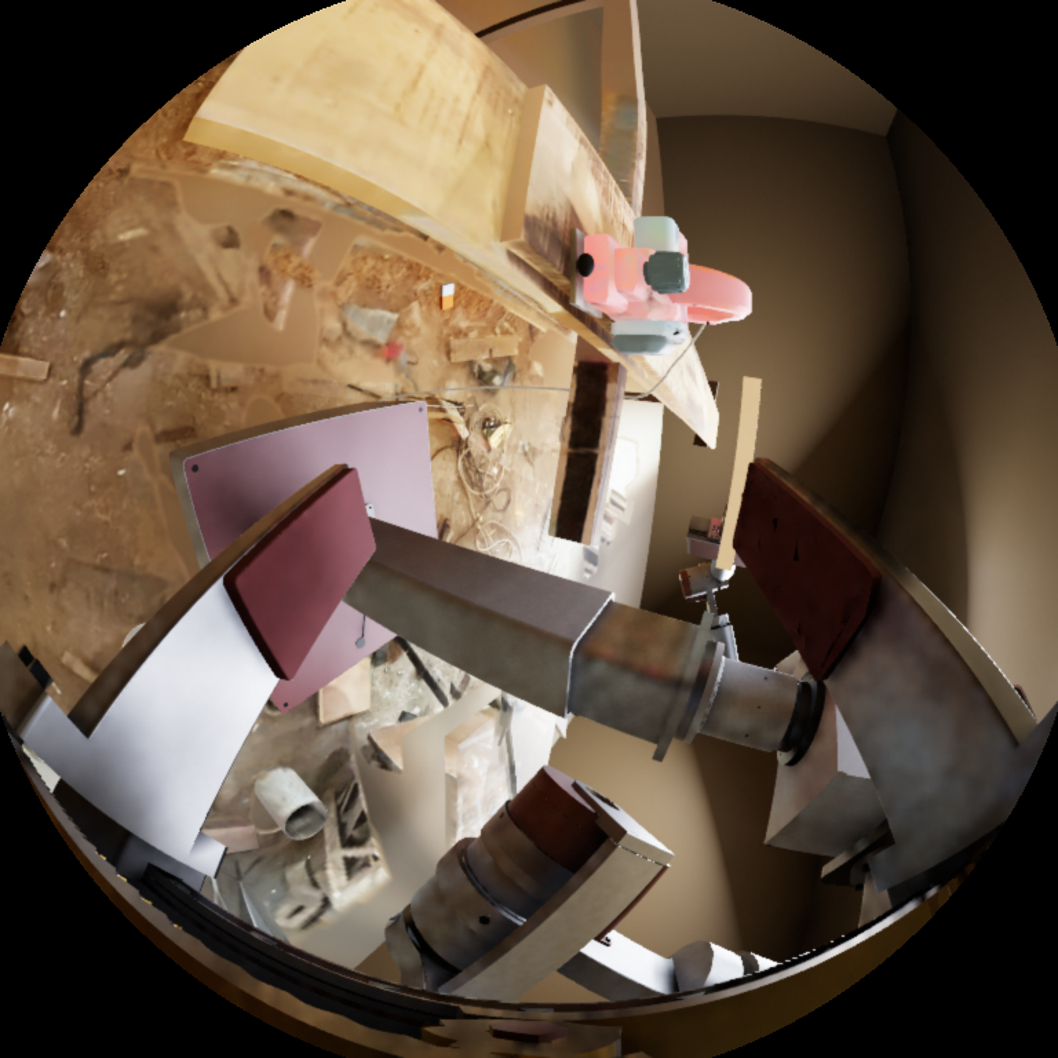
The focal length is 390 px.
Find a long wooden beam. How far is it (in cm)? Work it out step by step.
Position in the image: (586, 447)
Edges: (562, 436), (615, 444)
Size in the image = sqrt((615 - 562)^2 + (444 - 436)^2) = 54 px
True size ≈ 8.0 cm
Distance = focal length * true size / size in the image = 390 * 8.0 / 54 = 57.8 cm
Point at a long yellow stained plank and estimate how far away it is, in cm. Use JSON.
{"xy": [547, 192], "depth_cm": 22.3}
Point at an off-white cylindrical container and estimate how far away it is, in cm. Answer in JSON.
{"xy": [284, 799], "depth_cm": 81.4}
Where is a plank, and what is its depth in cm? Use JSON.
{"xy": [445, 104], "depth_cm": 13.6}
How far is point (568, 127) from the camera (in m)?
0.22
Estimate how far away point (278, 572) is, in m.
0.05
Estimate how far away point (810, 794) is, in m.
0.24
